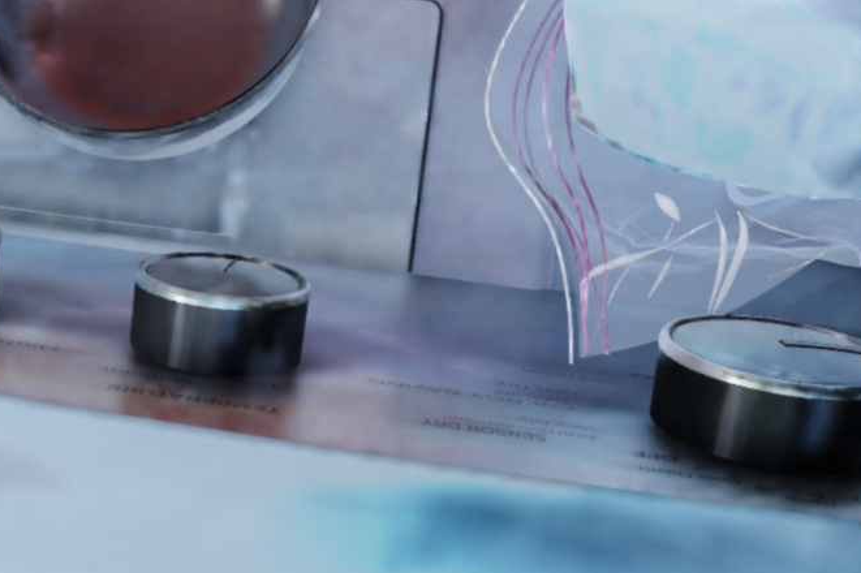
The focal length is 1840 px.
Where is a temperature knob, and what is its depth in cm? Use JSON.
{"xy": [222, 291], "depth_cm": 47.8}
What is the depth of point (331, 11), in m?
0.64
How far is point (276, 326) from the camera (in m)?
0.48
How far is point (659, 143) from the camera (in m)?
0.55
